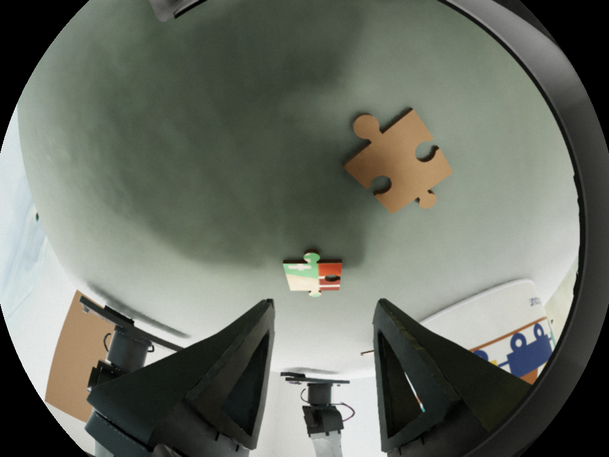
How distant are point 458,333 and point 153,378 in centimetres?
20.9

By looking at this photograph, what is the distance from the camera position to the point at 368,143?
0.205 ft

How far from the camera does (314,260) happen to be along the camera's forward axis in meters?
0.11

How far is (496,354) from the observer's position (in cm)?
10.3

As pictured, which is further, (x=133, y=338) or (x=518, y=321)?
(x=133, y=338)

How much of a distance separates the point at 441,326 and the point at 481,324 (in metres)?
0.04

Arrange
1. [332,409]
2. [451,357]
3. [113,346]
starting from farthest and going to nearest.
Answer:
[332,409]
[113,346]
[451,357]

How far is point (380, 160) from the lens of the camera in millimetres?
65

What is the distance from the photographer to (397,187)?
0.07 meters

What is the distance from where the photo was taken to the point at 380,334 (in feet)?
0.27

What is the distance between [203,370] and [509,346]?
0.684ft

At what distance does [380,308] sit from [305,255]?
0.141 ft

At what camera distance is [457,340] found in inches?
5.42

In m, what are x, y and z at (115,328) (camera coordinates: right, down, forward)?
(-0.278, 0.147, 0.208)

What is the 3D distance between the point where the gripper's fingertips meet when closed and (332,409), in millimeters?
533

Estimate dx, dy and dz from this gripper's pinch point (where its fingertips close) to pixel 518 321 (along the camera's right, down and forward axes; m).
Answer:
(0.173, 0.041, 0.013)

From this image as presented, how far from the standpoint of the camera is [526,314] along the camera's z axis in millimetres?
106

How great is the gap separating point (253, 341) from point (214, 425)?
31mm

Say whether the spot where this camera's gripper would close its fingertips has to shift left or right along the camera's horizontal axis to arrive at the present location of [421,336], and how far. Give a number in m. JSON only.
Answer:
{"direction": "right", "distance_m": 0.025}

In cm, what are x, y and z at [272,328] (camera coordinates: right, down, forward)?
(-1.4, 4.5, 8.9)

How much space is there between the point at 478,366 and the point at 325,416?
532 millimetres

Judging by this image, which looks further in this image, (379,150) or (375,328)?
(375,328)

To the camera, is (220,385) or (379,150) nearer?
(220,385)

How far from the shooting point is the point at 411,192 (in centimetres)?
7.3

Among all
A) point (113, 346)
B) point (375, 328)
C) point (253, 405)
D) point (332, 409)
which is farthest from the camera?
point (332, 409)

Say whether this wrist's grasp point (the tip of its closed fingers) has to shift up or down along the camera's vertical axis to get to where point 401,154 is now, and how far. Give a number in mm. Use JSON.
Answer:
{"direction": "up", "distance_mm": 62}

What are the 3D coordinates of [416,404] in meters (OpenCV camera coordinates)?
(0.043, 0.068, 0.056)
